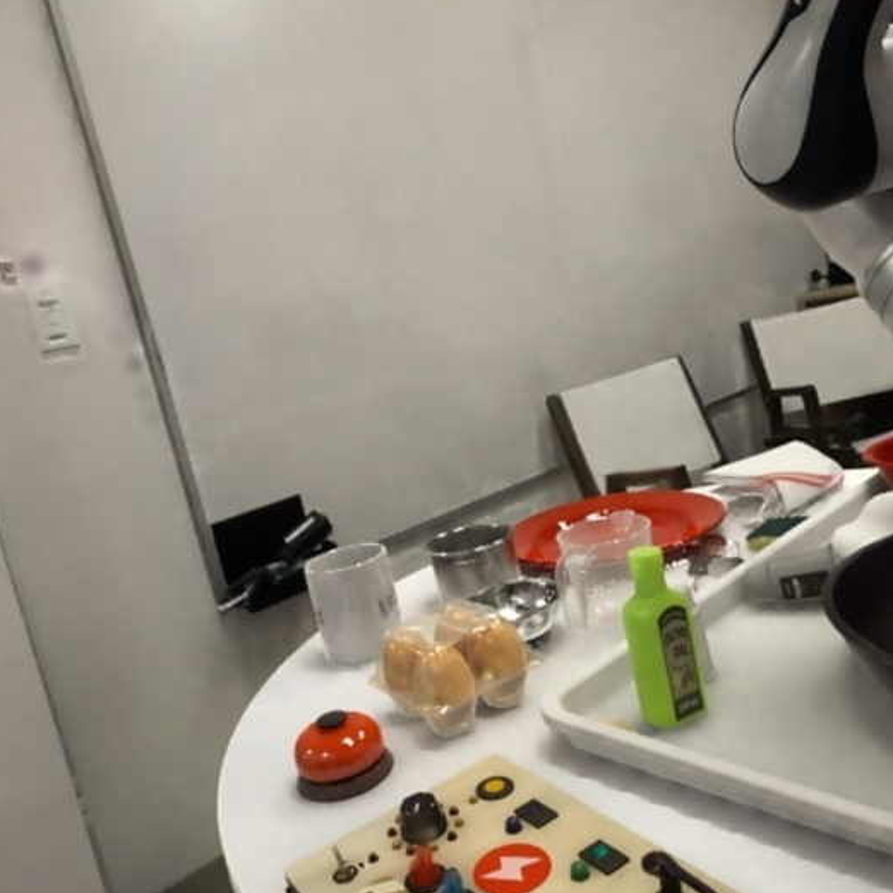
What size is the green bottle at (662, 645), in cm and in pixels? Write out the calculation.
Actual span ≈ 11.9 cm
Opposite edges: (643, 547), (678, 724)
Span in the image = √((678 - 643)² + (724 - 547)²) = 180 px
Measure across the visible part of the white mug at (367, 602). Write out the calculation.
Actual span ≈ 8.0 cm
Opposite edges: (315, 615), (397, 595)
Span in the image = √((397 - 315)² + (615 - 595)²) = 84 px
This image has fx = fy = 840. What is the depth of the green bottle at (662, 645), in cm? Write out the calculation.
Depth = focal length × actual span / span in the image = 840 × 11.9 / 180 = 55.5 cm
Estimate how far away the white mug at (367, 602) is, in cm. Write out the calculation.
Depth = focal length × actual span / span in the image = 840 × 8.0 / 84 = 80.0 cm
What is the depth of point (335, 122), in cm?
181.4
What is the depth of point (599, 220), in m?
2.294
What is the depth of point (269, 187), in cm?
172.3
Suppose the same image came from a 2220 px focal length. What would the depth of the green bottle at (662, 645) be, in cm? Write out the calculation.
Depth = focal length × actual span / span in the image = 2220 × 11.9 / 180 = 146.8 cm
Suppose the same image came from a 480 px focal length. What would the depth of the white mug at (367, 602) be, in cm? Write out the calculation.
Depth = focal length × actual span / span in the image = 480 × 8.0 / 84 = 45.7 cm
